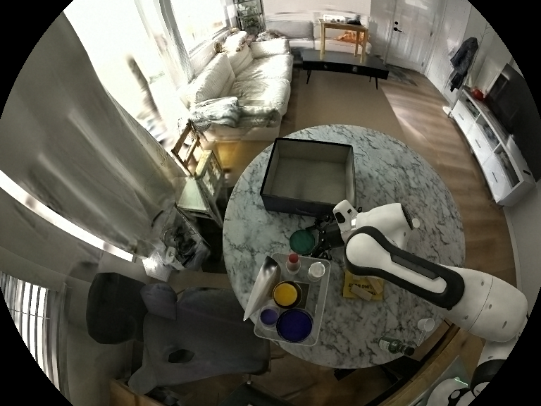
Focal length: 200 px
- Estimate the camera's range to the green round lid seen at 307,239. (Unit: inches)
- 25.3 inches.
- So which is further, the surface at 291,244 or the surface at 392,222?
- The surface at 291,244.
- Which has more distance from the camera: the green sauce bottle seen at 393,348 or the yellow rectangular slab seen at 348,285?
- The yellow rectangular slab.
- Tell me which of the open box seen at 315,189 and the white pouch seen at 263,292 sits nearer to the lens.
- The white pouch.
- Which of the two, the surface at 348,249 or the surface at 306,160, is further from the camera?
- The surface at 306,160.
